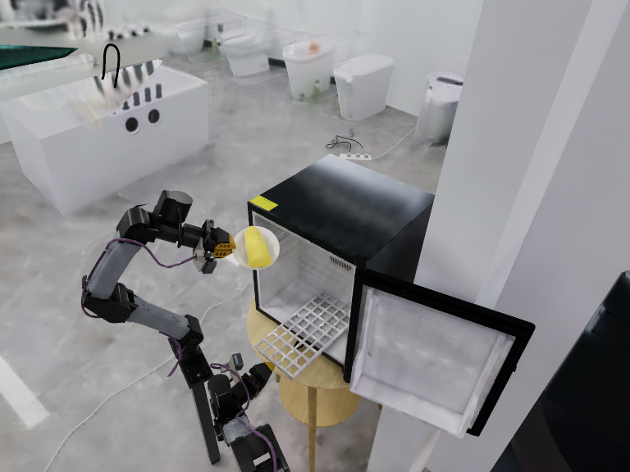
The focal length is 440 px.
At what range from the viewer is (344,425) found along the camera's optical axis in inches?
78.77

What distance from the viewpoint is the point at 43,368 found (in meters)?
2.175

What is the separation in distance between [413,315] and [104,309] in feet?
2.514

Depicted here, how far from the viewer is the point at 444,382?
114.8 centimetres

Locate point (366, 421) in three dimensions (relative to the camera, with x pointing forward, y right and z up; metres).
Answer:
(2.019, 0.236, -0.855)

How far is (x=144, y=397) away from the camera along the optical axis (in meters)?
2.072

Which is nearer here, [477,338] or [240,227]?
[477,338]

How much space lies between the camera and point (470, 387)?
3.656ft

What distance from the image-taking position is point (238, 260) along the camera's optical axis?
3.688 feet

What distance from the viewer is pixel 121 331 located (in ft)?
7.762

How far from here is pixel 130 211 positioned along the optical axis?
3.411 ft

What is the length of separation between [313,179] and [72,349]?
5.596 ft

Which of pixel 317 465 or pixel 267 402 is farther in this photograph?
pixel 267 402

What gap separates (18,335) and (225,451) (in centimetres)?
131.9

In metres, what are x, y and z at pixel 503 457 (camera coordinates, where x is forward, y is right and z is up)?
(1.913, 0.821, -0.967)

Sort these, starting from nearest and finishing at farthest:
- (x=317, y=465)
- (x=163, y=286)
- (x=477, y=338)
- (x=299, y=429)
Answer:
1. (x=477, y=338)
2. (x=317, y=465)
3. (x=299, y=429)
4. (x=163, y=286)

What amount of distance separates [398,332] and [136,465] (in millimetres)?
1395
